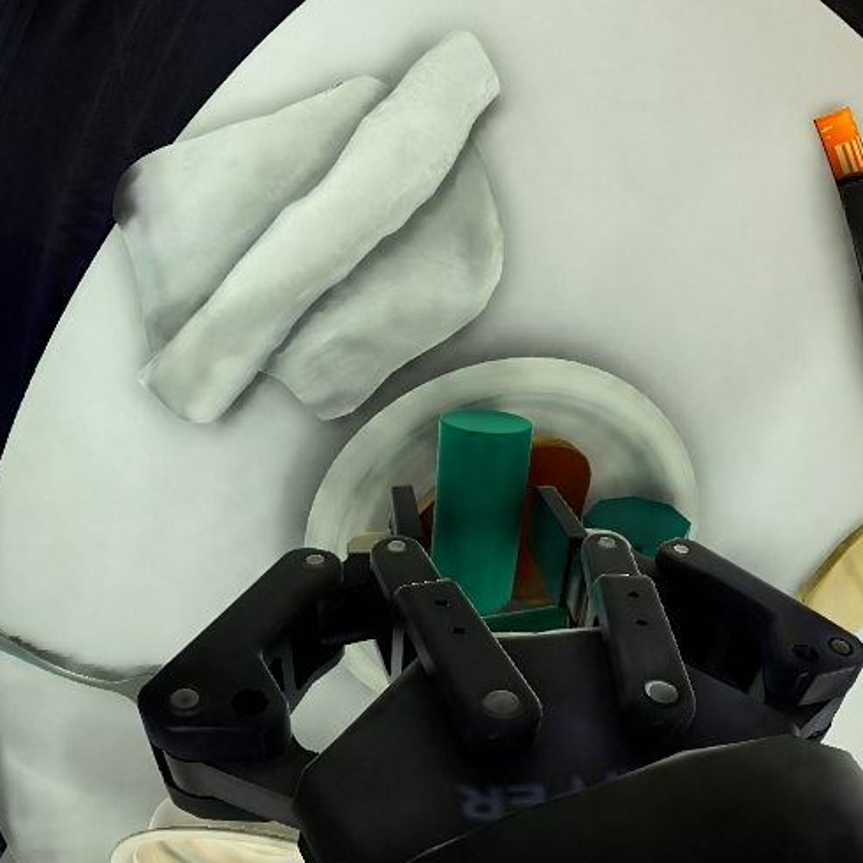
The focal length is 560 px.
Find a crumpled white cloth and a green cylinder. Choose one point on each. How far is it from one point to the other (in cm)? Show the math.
Crumpled white cloth: at (233, 222), depth ≈ 16.4 cm
Green cylinder: at (460, 546), depth ≈ 16.4 cm
Difference in the image plane ≈ 12.3 cm
Depth difference = 16.4 - 16.4 = 0.0 cm
Total distance = sqrt(difference in the image plane^2 + depth difference^2) = sqrt(12.3^2 + 0.0^2) = 12.3 cm
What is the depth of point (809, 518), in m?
0.203
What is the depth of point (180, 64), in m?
0.765
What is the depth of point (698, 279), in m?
0.172
